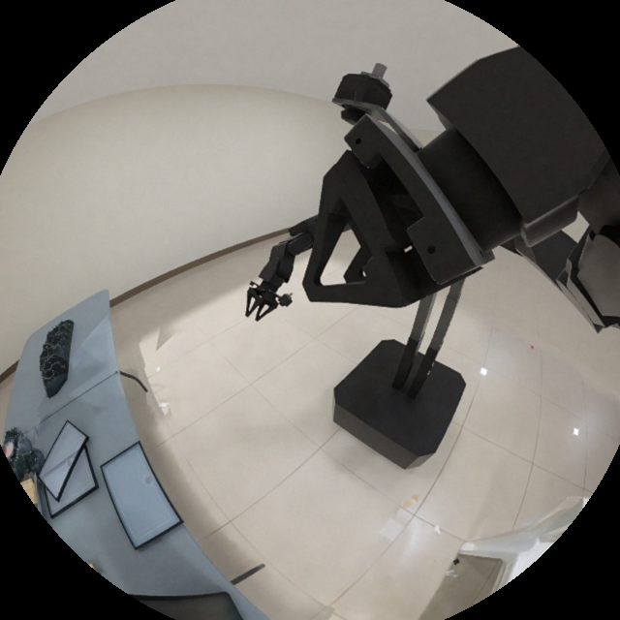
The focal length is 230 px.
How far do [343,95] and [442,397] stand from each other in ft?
4.23

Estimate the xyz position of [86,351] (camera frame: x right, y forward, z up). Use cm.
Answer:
(-93.5, 64.4, -17.2)

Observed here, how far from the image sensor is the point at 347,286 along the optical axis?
108 millimetres

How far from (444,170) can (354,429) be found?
121.3 centimetres

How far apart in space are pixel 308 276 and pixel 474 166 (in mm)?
106

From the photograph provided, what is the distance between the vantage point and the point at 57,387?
1.498ft

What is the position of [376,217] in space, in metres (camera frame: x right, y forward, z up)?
(0.024, 0.078, 0.034)

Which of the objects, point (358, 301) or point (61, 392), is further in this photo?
point (61, 392)

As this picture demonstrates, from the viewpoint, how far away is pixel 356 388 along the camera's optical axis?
112.6 centimetres

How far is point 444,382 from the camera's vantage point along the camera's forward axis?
110.5cm

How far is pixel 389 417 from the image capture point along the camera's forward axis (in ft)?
3.20

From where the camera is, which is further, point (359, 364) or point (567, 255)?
point (359, 364)

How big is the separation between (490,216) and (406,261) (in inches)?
1.57

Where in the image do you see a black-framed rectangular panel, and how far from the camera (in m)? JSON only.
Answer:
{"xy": [152, 511], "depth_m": 0.266}

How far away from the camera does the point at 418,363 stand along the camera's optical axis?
1.23 metres

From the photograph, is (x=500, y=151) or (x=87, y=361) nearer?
(x=500, y=151)

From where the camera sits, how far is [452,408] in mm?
963

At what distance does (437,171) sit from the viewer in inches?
2.62
